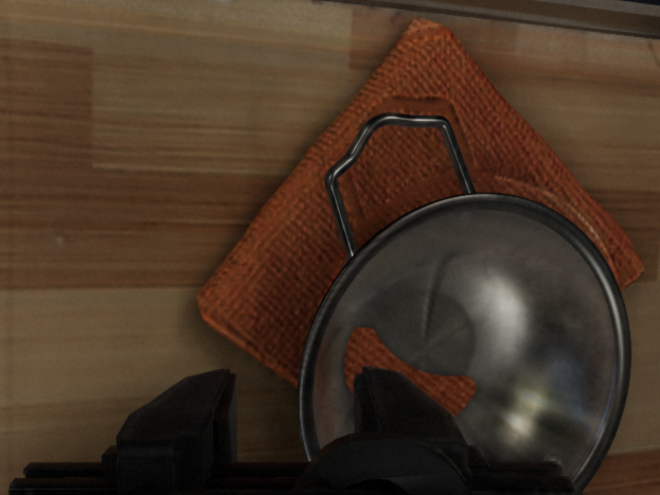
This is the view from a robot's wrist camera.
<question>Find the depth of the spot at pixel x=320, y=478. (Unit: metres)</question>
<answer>0.128 m.</answer>
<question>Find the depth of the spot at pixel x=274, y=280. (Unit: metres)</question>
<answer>0.203 m.</answer>
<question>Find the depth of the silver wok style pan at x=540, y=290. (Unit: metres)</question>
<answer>0.224 m.</answer>
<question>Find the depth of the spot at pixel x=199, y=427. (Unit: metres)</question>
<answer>0.137 m.</answer>
